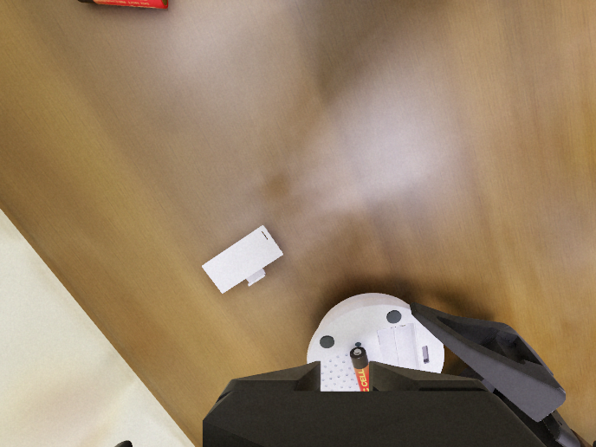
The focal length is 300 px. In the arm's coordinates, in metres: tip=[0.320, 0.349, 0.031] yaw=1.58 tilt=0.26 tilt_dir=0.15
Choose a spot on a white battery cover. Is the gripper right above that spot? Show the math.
White battery cover: at (236, 266)
Spot straight below the gripper: (340, 333)
Error right in the picture ≈ -0.069 m
Error up in the picture ≈ 0.029 m
Picture right, in the arm's axes = (cos(yaw), sin(yaw)) = (cos(1.58), sin(1.58)) = (-0.009, 1.000)
Picture up, in the arm's axes = (-sin(yaw), cos(yaw)) = (-1.000, -0.009)
Move = error right × picture right + error up × picture up = -0.069 × (-0.009, 1.000) + 0.029 × (-1.000, -0.009) = (-0.028, -0.069) m
New position = tip + move = (0.320, 0.349) + (-0.028, -0.069) = (0.292, 0.280) m
Length of the move = √((-0.028)² + (-0.069)²) = 0.074 m
Lined up (within 0.02 m)? 0.074 ≥ 0.02, so no
